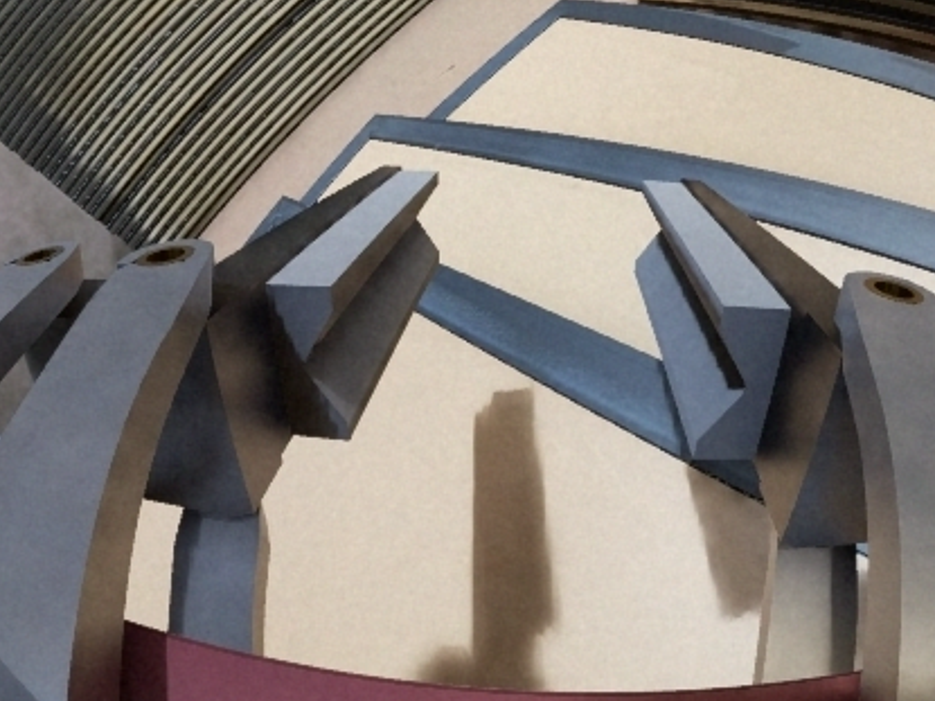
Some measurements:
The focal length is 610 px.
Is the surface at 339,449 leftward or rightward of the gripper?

left

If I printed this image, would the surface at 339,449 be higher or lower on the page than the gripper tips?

lower

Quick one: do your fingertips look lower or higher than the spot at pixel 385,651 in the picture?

higher

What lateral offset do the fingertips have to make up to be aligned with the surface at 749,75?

right by 3.1 in

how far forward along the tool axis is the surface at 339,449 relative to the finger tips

1.1 in

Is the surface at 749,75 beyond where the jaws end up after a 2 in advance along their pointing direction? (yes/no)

yes

